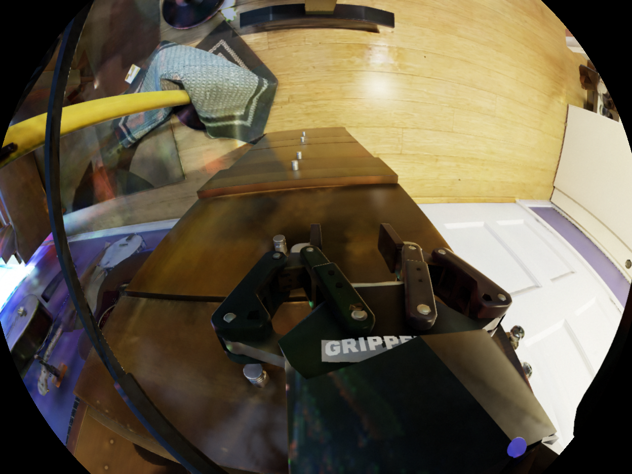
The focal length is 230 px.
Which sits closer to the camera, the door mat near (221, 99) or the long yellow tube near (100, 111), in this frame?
The long yellow tube.
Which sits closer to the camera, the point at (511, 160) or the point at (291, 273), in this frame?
The point at (291, 273).
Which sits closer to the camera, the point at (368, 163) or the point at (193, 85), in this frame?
The point at (368, 163).
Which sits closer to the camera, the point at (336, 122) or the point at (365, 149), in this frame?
The point at (365, 149).
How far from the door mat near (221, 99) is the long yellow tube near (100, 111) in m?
0.562 m.
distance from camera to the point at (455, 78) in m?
0.782 m.
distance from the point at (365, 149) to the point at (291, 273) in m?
0.528 m.
